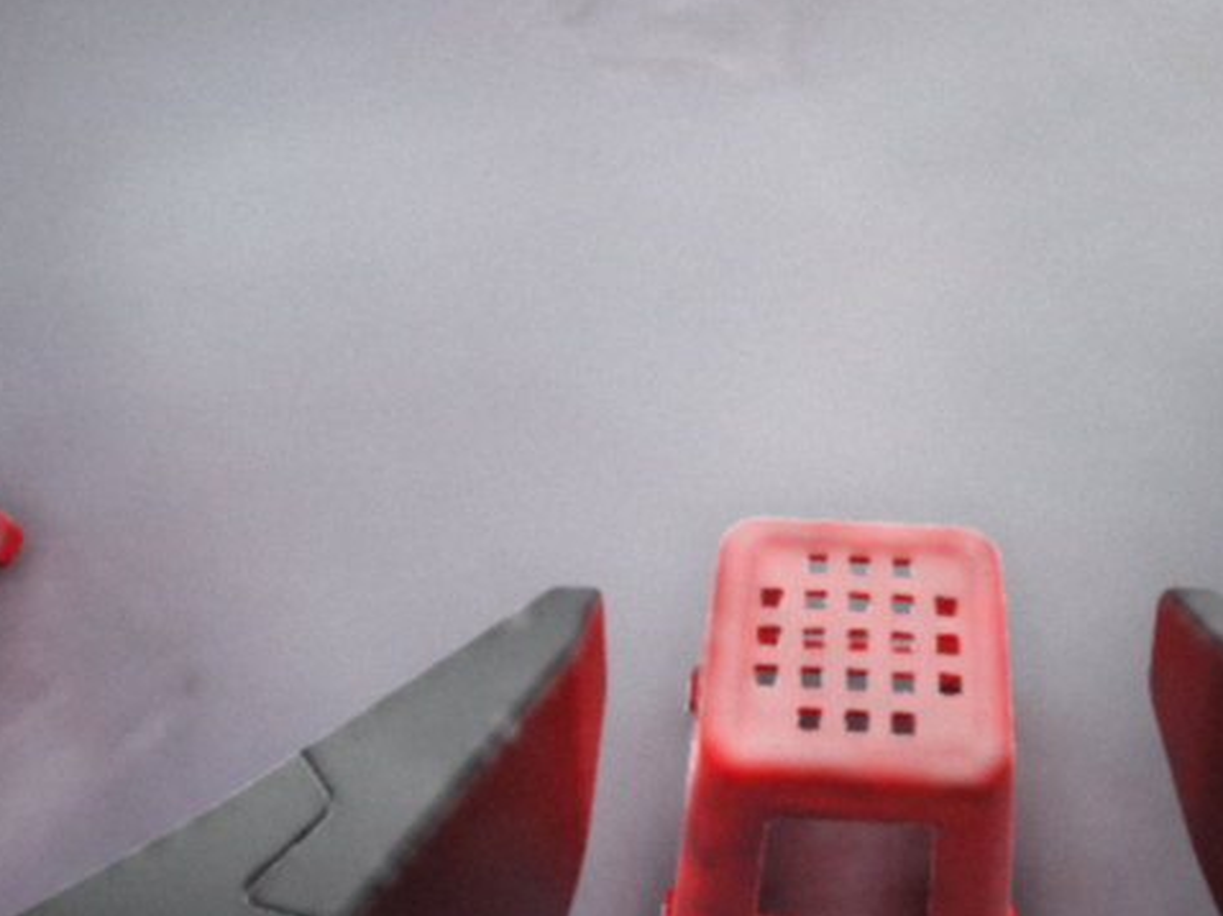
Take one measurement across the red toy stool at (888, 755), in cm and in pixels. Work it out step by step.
Real size ≈ 2.9 cm
Opposite edges: (691, 745), (1012, 762)
Apparent size = √((1012 − 691)² + (762 − 745)²) = 321 px
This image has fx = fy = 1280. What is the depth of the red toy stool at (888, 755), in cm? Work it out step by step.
Distance from the camera = focal length × real size ÷ apparent size = 1280 × 2.9 ÷ 321 = 11.6 cm
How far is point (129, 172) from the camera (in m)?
0.228
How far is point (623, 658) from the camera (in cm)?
16.4
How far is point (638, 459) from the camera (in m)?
0.186
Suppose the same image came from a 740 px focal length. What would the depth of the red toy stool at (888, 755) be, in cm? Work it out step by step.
Distance from the camera = focal length × real size ÷ apparent size = 740 × 2.9 ÷ 321 = 6.7 cm
